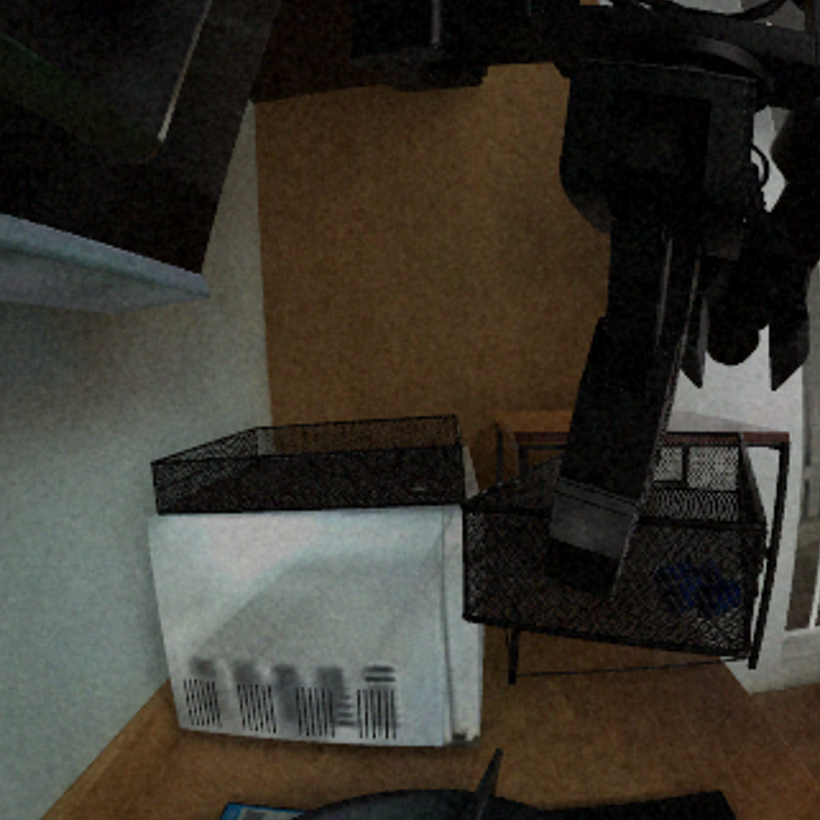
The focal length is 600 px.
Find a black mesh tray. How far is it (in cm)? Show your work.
Position in the image: (310, 484)
Opposite edges: (153, 474), (462, 459)
Apparent size = √((462 − 153)² + (474 − 459)²) = 309 px
Physical size ≈ 26.7 cm
Distance = focal length × physical size / apparent size = 600 × 26.7 / 309 = 51.8 cm
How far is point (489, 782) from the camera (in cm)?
35.3
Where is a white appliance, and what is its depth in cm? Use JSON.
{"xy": [376, 632], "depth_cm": 48.1}
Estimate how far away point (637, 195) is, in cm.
14.0
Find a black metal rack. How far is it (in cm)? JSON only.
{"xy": [765, 604], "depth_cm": 53.9}
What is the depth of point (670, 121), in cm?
13.4
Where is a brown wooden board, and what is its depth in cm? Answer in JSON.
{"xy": [542, 432], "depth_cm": 55.2}
